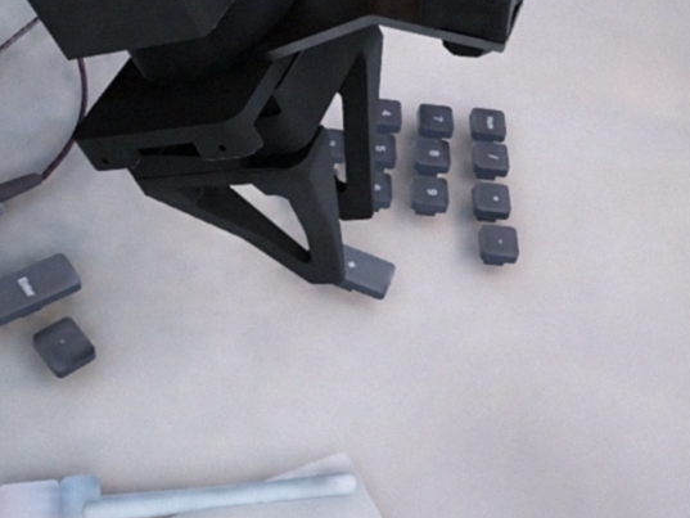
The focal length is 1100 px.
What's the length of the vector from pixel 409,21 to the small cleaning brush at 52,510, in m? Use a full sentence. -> Taking depth into account, pixel 409,21 and the small cleaning brush at 52,510 are 0.190 meters apart.
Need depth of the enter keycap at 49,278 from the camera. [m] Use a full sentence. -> The enter keycap at 49,278 has a depth from the camera of 0.401 meters.
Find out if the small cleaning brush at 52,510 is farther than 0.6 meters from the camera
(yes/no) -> no
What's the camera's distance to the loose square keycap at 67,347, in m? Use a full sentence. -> The loose square keycap at 67,347 appears at a camera distance of 0.386 meters.
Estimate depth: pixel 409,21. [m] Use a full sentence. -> Pixel 409,21 lies at roughly 0.307 meters from the camera.
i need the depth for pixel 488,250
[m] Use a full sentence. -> Pixel 488,250 sits 0.442 meters from the camera.
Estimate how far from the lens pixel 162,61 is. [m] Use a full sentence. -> The distance between the lens and pixel 162,61 is 0.329 meters.
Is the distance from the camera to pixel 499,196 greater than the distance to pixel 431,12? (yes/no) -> yes
